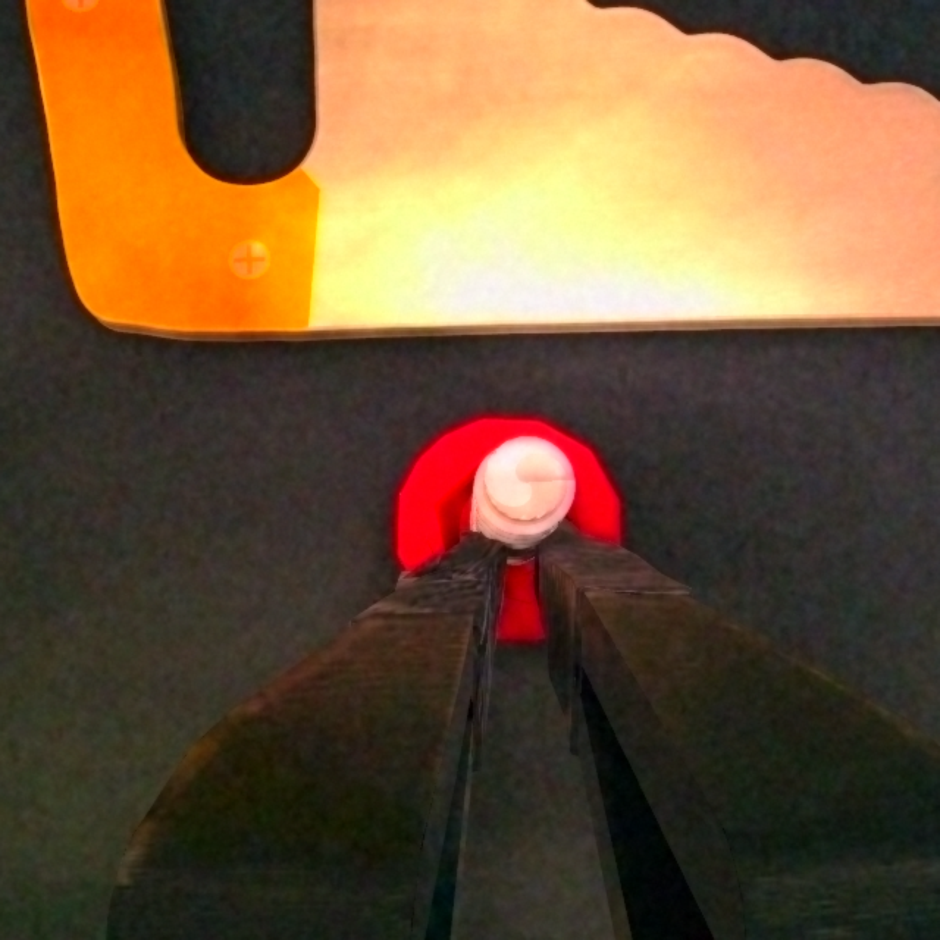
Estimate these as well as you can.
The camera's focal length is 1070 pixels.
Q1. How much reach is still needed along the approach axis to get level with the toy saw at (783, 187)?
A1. 58 mm more.

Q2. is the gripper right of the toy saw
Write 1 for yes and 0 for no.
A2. 0

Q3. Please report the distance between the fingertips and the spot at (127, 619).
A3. The spot at (127, 619) is 65 mm away.

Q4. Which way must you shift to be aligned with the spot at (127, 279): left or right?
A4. I'd say left.

